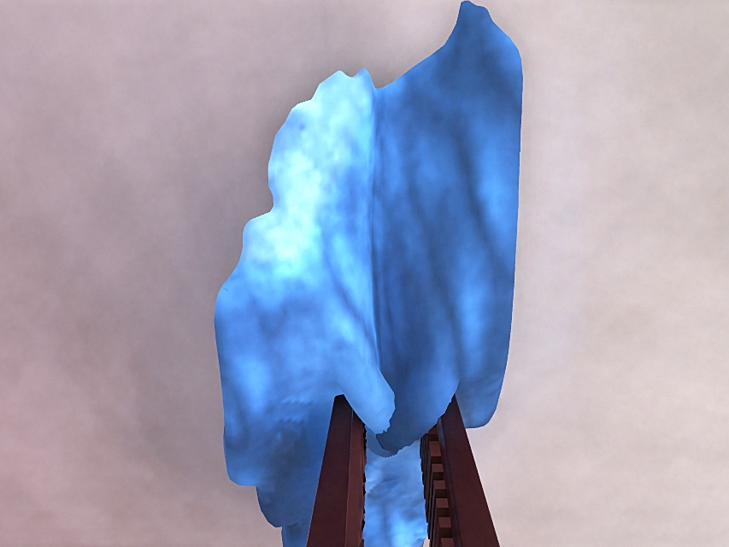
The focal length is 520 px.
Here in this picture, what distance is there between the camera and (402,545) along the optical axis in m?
0.17

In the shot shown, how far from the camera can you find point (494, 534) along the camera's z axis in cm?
8.7

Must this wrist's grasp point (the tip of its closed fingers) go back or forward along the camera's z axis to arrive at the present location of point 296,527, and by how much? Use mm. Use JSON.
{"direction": "forward", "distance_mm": 18}

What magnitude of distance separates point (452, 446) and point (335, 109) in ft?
0.23

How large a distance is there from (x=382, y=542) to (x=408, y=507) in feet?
0.05

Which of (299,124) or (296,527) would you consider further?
(296,527)

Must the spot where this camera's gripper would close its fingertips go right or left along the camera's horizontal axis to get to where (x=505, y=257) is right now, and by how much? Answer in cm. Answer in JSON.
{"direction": "right", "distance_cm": 2.2}

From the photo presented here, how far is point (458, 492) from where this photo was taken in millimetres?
95

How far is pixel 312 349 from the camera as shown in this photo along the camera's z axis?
11.0 cm

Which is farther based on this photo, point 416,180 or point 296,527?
point 296,527

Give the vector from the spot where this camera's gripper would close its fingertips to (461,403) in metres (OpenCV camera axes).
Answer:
(0.017, -0.003, 0.001)

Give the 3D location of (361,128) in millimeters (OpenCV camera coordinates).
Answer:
(-1, -29, 105)

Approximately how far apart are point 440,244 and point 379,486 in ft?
0.28

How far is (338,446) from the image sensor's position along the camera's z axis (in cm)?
10.5

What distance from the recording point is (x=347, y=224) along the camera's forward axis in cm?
11.1

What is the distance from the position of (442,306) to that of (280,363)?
0.04 metres

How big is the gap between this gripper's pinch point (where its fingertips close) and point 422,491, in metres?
0.05

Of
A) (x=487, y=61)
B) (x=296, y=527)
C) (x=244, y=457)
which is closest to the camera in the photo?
(x=487, y=61)

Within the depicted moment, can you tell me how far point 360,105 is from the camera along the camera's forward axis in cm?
10.3

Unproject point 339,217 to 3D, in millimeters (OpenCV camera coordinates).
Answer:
(-5, -12, 109)

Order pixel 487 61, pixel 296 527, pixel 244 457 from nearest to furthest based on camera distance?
pixel 487 61
pixel 244 457
pixel 296 527

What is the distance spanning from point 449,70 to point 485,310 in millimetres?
49

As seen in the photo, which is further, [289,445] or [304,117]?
[289,445]

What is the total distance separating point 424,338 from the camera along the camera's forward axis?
112 millimetres

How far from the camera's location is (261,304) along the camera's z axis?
10.4cm

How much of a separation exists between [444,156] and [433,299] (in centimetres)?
3.0

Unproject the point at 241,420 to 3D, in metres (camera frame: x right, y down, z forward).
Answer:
(-0.026, 0.031, 0.110)
